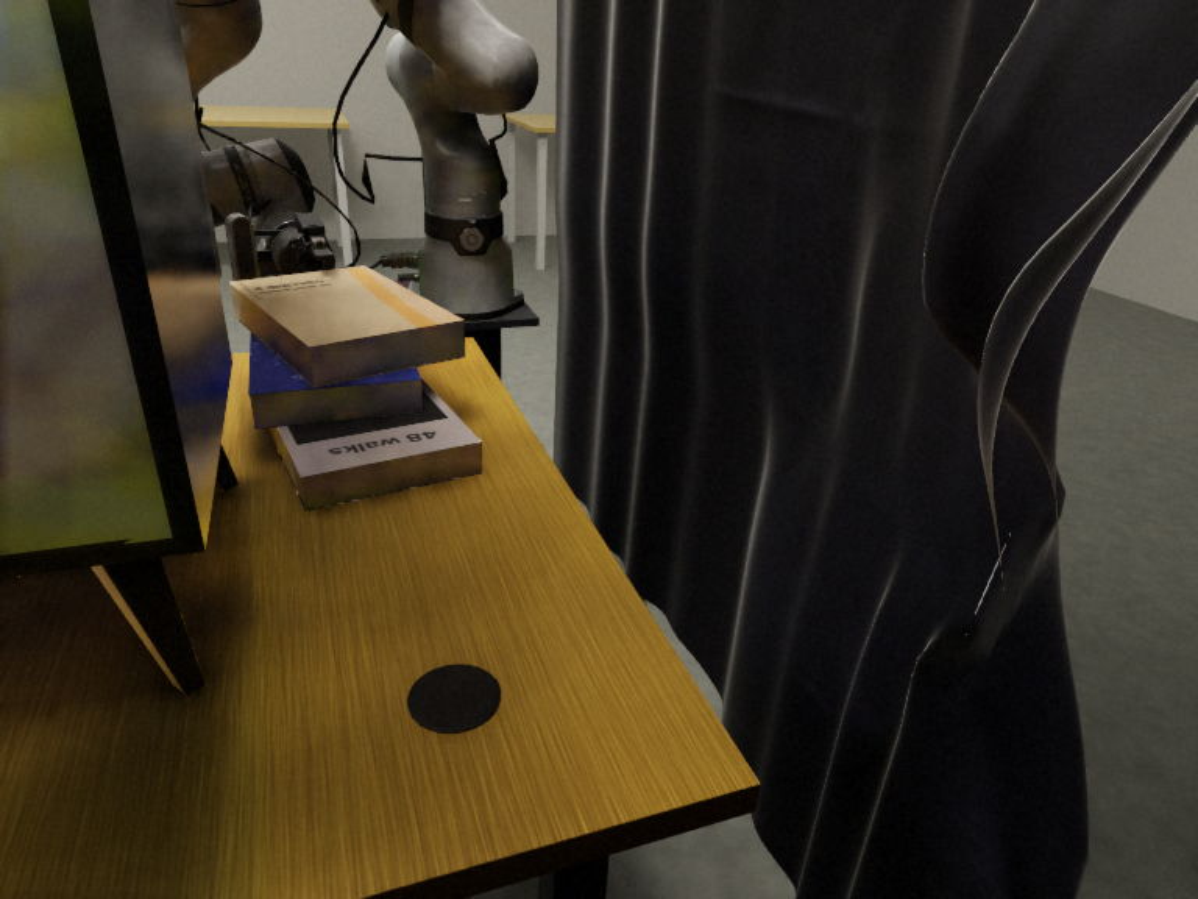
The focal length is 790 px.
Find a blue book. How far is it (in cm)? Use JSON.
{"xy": [339, 401], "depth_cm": 79.9}
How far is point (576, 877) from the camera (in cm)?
54.8
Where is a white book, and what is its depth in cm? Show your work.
Position in the image: (403, 442)
Edges: (290, 476), (464, 424)
Span in the image = √((464 - 290)² + (476 - 424)²) = 182 px
Real span ≈ 17.4 cm
Depth = focal length × real span / span in the image = 790 × 17.4 / 182 = 75.5 cm
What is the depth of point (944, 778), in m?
0.804
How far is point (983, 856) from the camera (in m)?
0.789
